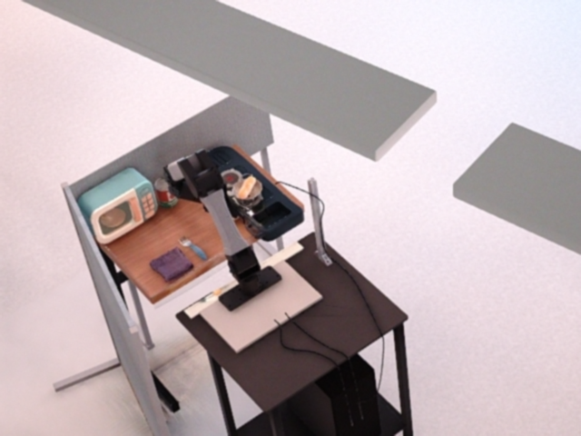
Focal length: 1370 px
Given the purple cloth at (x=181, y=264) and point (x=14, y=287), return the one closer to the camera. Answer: Between the purple cloth at (x=181, y=264) and point (x=14, y=287), the lens is nearest to the purple cloth at (x=181, y=264).
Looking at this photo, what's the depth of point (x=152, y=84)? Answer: Along the camera's viewing axis, point (x=152, y=84) is 6.09 meters out.
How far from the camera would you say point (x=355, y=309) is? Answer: Point (x=355, y=309) appears at a camera distance of 4.12 meters.
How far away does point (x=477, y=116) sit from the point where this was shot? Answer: Seen from the camera, point (x=477, y=116) lies at a depth of 5.70 meters.
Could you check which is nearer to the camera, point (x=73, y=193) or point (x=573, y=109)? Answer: In the comparison between point (x=73, y=193) and point (x=573, y=109), the closer to the camera is point (x=73, y=193).
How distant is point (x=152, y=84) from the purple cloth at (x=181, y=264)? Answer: The straight-line distance between the purple cloth at (x=181, y=264) and point (x=152, y=84) is 1.96 meters.
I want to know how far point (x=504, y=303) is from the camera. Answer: The camera is separated from point (x=504, y=303) by 4.99 meters.
